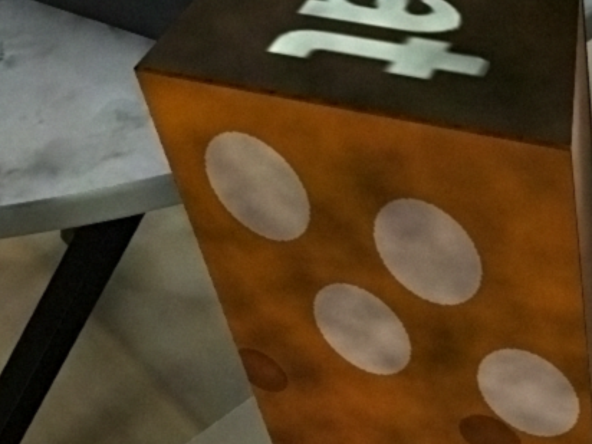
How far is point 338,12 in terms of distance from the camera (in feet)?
1.050

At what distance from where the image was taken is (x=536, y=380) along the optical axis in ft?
1.078

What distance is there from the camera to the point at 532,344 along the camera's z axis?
1.048 feet

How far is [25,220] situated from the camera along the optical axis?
1.721ft

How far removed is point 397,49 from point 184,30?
0.192ft

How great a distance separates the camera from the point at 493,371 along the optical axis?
1.094 ft

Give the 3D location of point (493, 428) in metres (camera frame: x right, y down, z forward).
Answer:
(0.060, 0.063, 0.351)

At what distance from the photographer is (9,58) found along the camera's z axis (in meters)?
0.598

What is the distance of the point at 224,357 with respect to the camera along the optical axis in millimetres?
1389

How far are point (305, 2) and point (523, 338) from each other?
10.9 cm

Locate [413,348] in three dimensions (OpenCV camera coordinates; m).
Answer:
(0.034, 0.037, 0.342)

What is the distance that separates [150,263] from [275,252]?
118.9 centimetres

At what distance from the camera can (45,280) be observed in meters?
1.516

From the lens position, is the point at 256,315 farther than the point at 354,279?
Yes

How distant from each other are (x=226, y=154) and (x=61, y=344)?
35.82 inches

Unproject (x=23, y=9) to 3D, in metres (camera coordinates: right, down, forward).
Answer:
(-0.138, -0.108, 0.627)

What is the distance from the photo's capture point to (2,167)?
0.540 m

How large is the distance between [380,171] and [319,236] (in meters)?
0.034

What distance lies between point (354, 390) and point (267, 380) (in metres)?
0.032
